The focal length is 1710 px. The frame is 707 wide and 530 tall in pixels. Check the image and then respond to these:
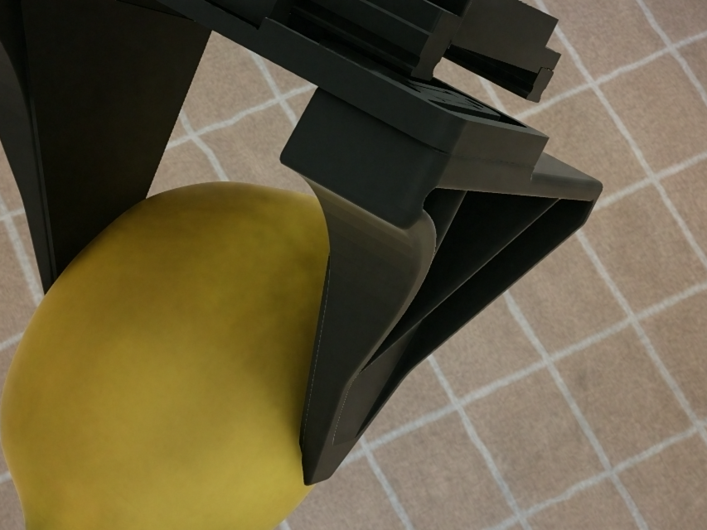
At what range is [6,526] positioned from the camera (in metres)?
0.60

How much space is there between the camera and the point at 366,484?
2.022 feet

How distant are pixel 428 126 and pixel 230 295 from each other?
97mm

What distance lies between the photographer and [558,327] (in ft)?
2.13

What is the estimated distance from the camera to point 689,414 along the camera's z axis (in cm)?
63.9

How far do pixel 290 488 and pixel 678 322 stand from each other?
1.165 ft

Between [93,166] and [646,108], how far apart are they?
401 millimetres

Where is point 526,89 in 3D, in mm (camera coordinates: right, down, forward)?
(32, -32, 311)

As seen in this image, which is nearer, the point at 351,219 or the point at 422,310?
the point at 351,219

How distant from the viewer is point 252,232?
0.32 m

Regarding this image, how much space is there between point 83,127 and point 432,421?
328 mm

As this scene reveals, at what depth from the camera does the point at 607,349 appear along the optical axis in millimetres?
646

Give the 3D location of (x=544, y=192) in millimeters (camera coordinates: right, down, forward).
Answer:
(32, -12, 284)

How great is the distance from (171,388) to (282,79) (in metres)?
0.38

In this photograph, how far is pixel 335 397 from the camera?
305mm

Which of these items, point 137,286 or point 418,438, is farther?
point 418,438

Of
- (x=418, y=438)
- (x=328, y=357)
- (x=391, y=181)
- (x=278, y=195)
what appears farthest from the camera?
(x=418, y=438)

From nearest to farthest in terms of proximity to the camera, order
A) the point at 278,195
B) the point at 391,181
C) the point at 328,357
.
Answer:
the point at 391,181 < the point at 328,357 < the point at 278,195

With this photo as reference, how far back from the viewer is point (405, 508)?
61.4 centimetres

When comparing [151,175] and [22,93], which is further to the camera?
[151,175]

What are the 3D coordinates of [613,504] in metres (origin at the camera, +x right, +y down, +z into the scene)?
(0.095, 0.087, 0.622)

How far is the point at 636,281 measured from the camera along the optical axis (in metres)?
0.66

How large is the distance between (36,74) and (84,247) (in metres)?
0.05
